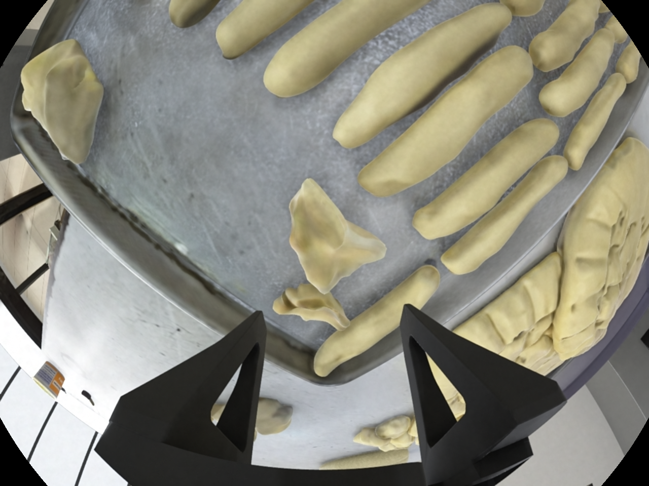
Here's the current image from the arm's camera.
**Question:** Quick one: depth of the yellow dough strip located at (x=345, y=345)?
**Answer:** Roughly 20.5 cm from the viewpoint.

